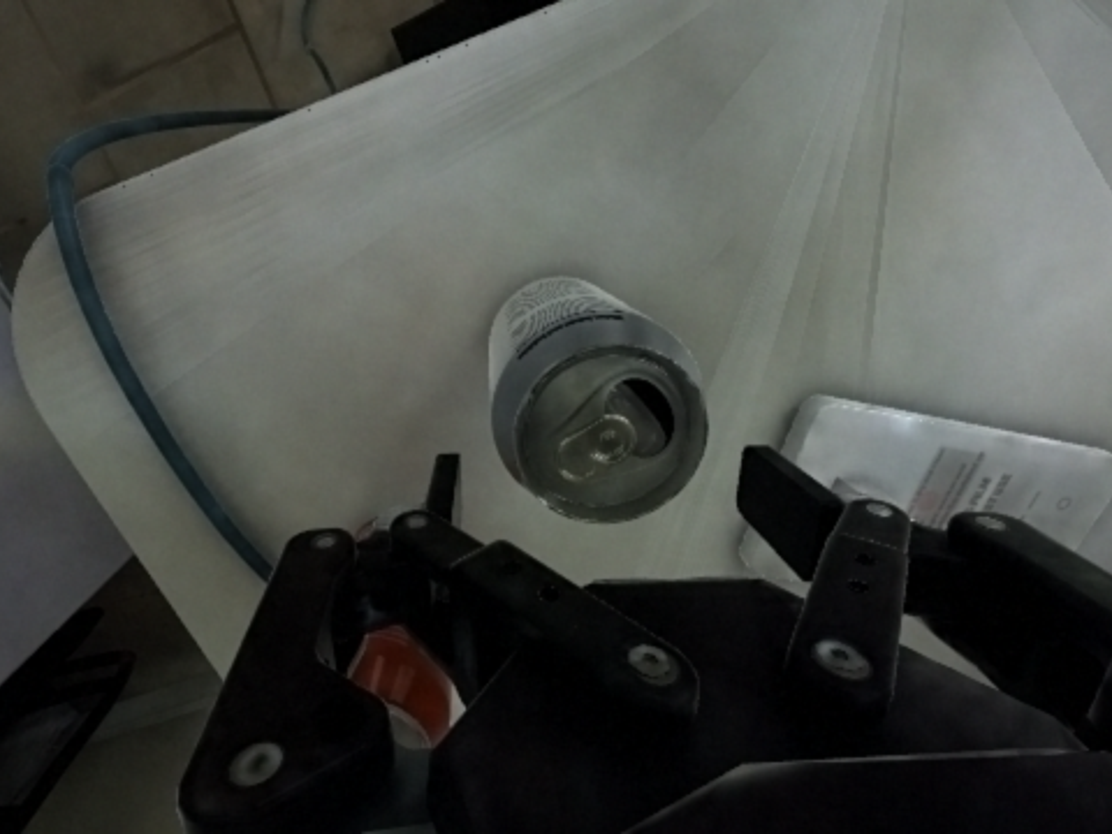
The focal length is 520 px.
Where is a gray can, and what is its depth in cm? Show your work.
Position in the image: (571, 401)
Edge pixels: (491, 399), (704, 399)
Span in pixels = 704 - 491 = 213 px
Real span: about 5.9 cm
Depth = focal length * real span / span in pixels = 520 * 5.9 / 213 = 14.4 cm
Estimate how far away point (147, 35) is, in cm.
84.1
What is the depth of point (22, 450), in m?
0.842
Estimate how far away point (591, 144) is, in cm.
22.9
